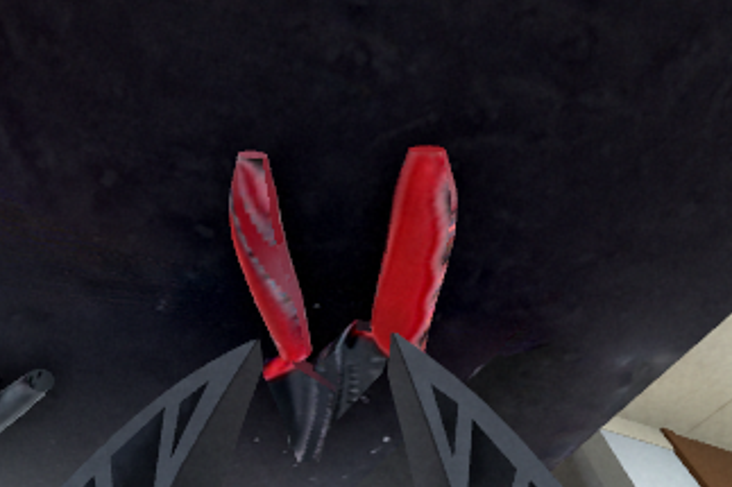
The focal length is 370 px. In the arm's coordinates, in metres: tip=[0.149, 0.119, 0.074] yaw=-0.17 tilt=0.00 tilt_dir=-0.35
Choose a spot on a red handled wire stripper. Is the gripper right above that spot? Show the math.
Red handled wire stripper: pixel (250, 200)
Spot straight below the gripper: (327, 277)
Offset right in the image ≈ -0.020 m
Offset up in the image ≈ 0.036 m
Image right, in the arm's axes = (cos(yaw), sin(yaw)) = (cos(-0.17), sin(-0.17)) = (0.986, -0.169)
Image up, in the arm's axes = (-sin(yaw), cos(yaw)) = (0.169, 0.986)
Move = offset right × image right + offset up × image up = -0.020 × (0.986, -0.169) + 0.036 × (0.169, 0.986) = (-0.014, 0.039) m
New position = tip + move = (0.149, 0.119) + (-0.014, 0.039) = (0.135, 0.158) m
Length of the move = √((-0.014)² + 0.039²) = 0.041 m
Lined up (within 0.02 m)? 0.041 ≥ 0.02, so no
